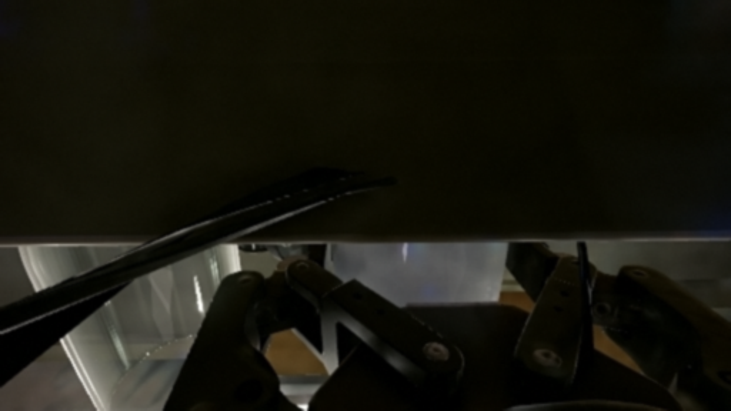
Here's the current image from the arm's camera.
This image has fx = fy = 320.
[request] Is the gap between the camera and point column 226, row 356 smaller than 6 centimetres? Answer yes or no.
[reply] no
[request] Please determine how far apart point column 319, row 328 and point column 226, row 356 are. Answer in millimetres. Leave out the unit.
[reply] 43
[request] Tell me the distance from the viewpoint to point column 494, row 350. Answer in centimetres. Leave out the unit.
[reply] 8.3
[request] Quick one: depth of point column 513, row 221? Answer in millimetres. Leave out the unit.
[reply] 55
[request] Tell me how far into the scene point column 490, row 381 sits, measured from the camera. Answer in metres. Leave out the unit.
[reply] 0.074
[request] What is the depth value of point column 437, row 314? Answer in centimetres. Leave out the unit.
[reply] 9.6
